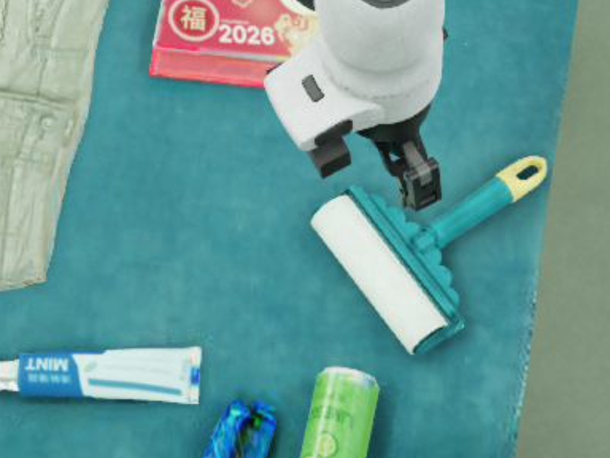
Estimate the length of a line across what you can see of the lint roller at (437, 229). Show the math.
Real size ≈ 21.3 cm
Edges: (361, 289), (534, 156)
Apparent size = sqrt((534 - 361)^2 + (289 - 156)^2) = 218 px
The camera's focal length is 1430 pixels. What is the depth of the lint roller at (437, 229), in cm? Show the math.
Depth = focal length * real size / apparent size = 1430 * 21.3 / 218 = 139.7 cm
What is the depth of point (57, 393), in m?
1.335
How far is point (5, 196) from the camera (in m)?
1.412
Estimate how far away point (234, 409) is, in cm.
131.6
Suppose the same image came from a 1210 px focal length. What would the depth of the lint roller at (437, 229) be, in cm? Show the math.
Depth = focal length * real size / apparent size = 1210 * 21.3 / 218 = 118.2 cm
